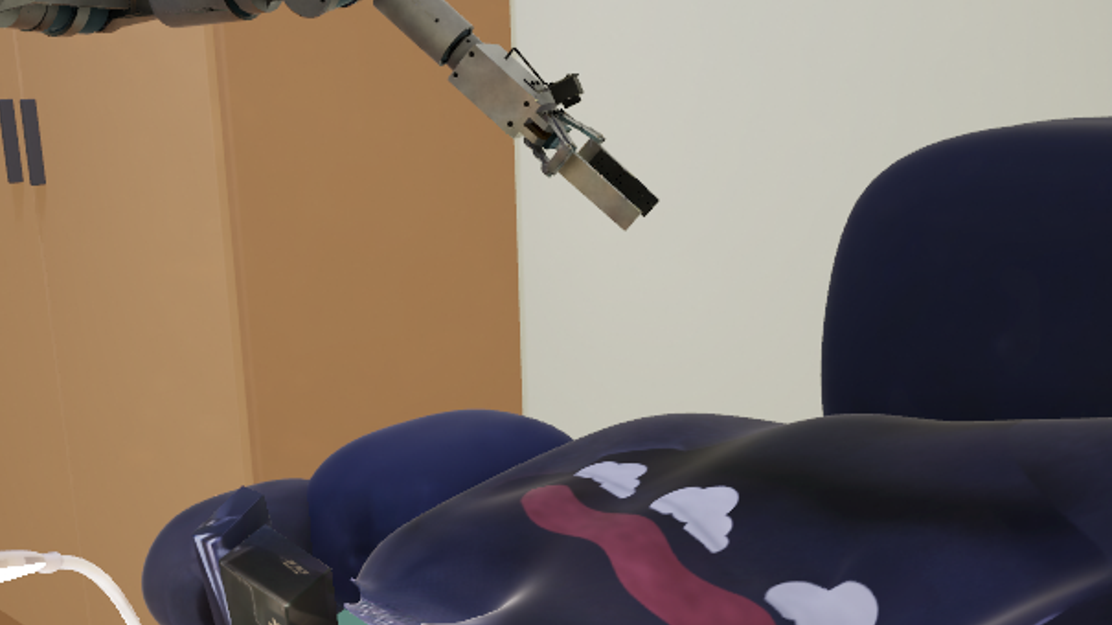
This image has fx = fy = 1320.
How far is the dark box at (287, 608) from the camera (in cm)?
82.2
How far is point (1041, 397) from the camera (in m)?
0.819
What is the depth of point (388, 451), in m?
0.898
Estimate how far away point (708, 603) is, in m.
0.631
